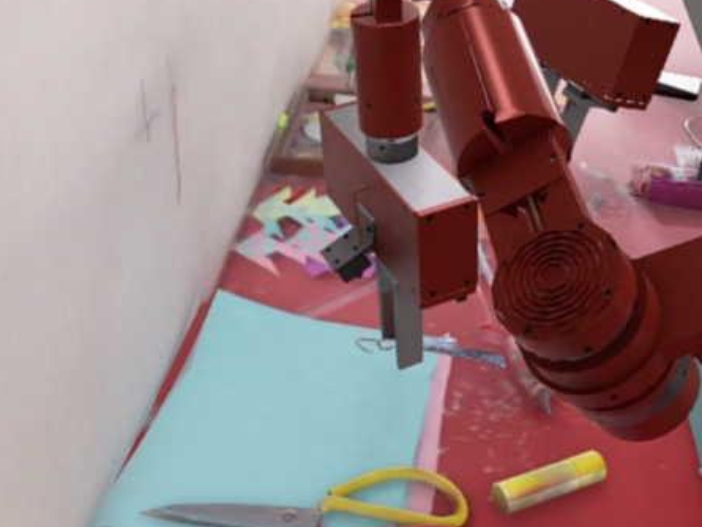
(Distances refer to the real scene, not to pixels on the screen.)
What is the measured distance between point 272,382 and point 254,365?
2.5 cm

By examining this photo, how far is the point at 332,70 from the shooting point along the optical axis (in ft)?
4.99

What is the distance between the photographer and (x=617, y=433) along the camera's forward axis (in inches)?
20.75

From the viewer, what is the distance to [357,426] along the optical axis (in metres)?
0.86

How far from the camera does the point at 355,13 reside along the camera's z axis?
656 mm

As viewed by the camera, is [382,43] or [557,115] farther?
[382,43]

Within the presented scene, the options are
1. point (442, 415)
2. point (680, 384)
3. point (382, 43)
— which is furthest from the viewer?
point (442, 415)

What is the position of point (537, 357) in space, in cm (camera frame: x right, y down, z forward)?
(8.5, 4.3, 48.0)

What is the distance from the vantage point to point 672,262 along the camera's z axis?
0.49 metres

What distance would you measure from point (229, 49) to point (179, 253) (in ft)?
0.72

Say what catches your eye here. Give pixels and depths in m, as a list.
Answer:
- pink sheet [425, 455]: 0.844 m
- blue tassel [434, 343]: 0.830 m

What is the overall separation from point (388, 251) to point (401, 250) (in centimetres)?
2.5

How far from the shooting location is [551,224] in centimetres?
47.7

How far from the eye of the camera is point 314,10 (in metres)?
1.48

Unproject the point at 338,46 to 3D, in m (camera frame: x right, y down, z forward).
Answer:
(-0.019, -0.330, 1.603)

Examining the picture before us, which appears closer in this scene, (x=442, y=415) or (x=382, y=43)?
(x=382, y=43)

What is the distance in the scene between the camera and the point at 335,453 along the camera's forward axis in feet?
2.75

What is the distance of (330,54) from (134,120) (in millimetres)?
846
